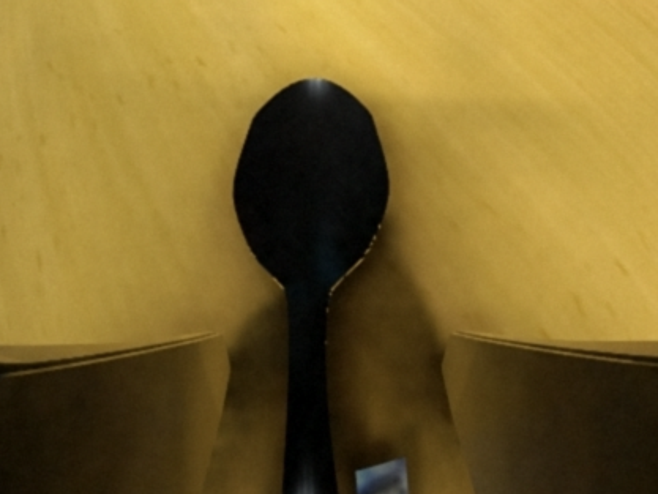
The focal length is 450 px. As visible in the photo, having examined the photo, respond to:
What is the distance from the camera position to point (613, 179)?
0.393ft

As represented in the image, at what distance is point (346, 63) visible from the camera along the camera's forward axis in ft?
0.447

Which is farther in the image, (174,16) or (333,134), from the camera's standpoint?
(174,16)

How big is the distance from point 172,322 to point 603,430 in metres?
0.092

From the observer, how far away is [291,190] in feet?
0.377

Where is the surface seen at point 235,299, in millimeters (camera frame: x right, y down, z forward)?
(-22, 13, 106)

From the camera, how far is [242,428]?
0.095 metres

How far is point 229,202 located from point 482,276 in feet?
0.220

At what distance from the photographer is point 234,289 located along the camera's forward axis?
0.352 feet

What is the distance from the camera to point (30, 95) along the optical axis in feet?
0.436

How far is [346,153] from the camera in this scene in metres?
0.116

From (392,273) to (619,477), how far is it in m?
0.078

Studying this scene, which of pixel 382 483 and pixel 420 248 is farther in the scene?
pixel 420 248

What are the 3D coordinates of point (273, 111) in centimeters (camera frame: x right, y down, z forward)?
(-1.5, -3.6, 11.7)

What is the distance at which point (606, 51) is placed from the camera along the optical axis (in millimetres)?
143

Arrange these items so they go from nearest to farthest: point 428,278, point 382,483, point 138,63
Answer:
point 382,483 → point 428,278 → point 138,63

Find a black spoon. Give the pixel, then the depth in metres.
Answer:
[302, 224], 0.111 metres

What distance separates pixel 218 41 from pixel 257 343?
10.2 centimetres
